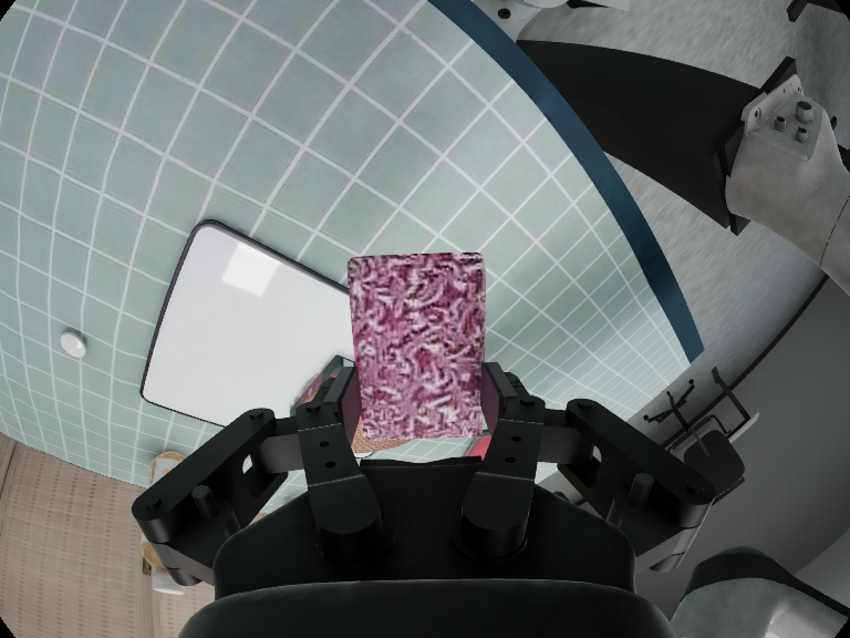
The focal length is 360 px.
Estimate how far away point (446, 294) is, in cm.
14.5
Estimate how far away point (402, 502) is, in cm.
6.9
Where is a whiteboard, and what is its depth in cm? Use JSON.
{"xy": [224, 290], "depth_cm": 23.4}
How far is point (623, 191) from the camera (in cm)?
27.3
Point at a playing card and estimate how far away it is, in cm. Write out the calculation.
Position in the image: (429, 390)
Endpoints: (353, 348), (484, 343)
Span in the image = sqrt((484 - 353)**2 + (348 - 343)**2) = 131 px
Physical span ~ 5.6 cm
Depth = focal length * physical span / span in the image = 360 * 5.6 / 131 = 15.4 cm
